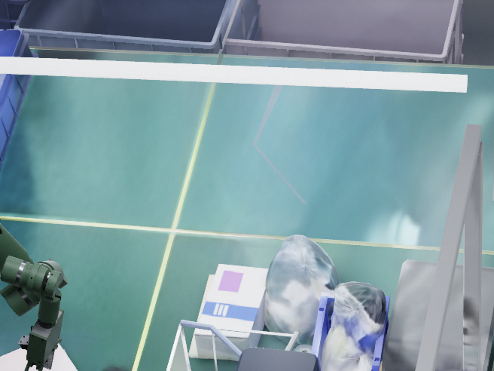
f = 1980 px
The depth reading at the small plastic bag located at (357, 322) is 14.3 ft.
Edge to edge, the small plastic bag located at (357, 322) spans 0.4 ft.
